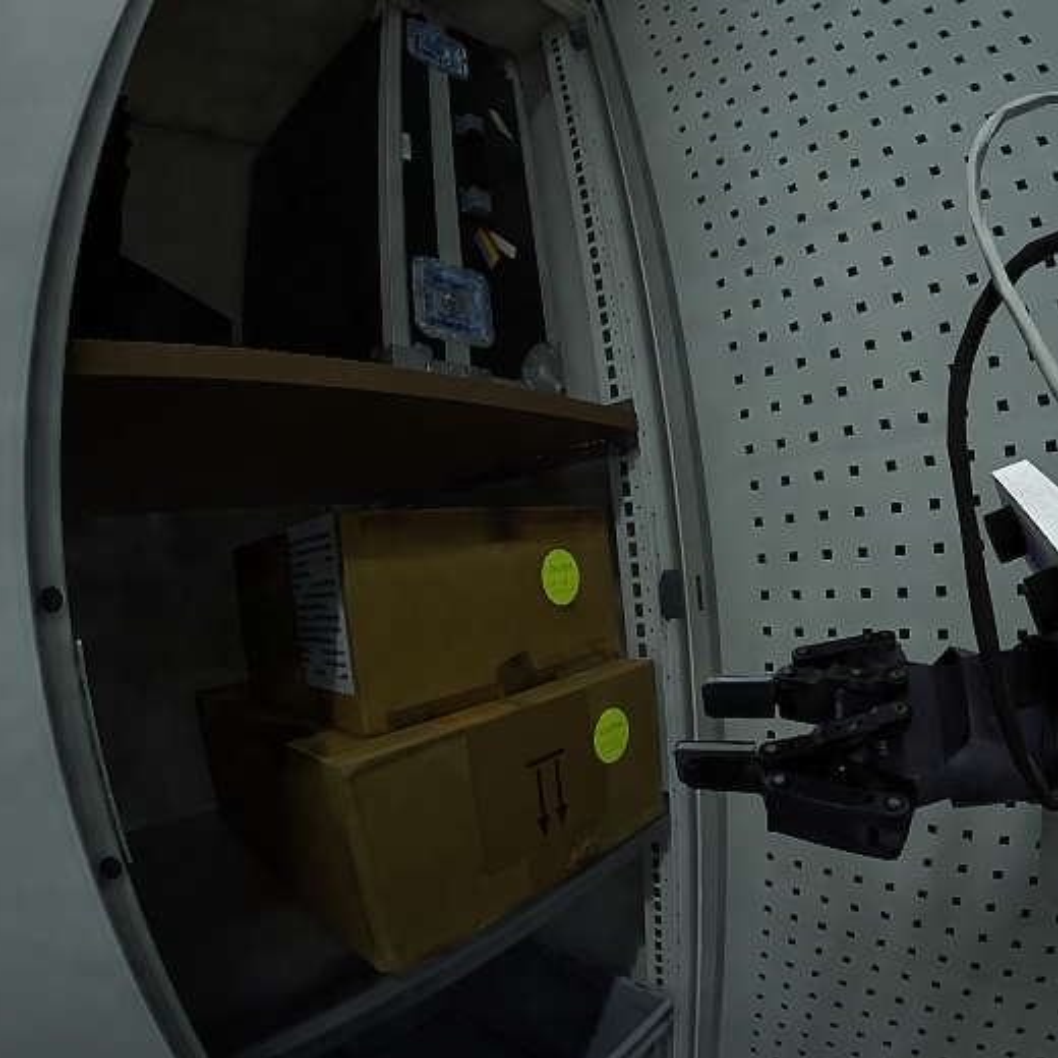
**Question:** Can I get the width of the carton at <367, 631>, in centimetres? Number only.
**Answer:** 19.0

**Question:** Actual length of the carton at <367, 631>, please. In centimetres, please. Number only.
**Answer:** 44.9

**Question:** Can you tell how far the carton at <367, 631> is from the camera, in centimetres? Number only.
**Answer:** 47.5

